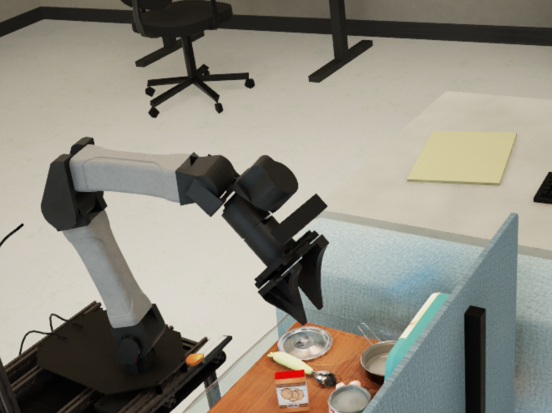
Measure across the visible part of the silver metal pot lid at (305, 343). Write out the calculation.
Actual size ≈ 10.1 cm
Edges: (277, 343), (332, 343)
Apparent size = 332 − 277 = 55 px
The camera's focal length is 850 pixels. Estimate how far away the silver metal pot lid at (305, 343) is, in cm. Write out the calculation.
Distance = focal length × actual size / apparent size = 850 × 10.1 / 55 = 156.1 cm
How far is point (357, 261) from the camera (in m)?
1.613
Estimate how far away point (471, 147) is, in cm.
207.5
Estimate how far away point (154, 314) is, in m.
1.470
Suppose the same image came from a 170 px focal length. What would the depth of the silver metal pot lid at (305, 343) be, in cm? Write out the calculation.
Distance = focal length × actual size / apparent size = 170 × 10.1 / 55 = 31.2 cm
